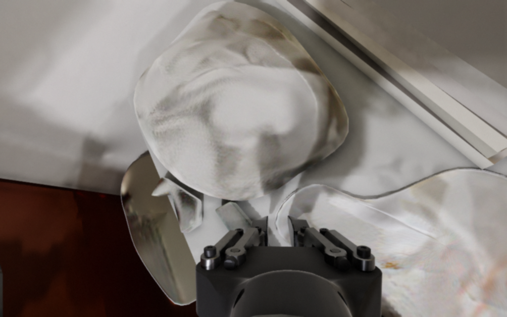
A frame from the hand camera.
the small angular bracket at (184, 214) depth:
10.4 in
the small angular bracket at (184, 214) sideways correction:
Left: 4.0 in
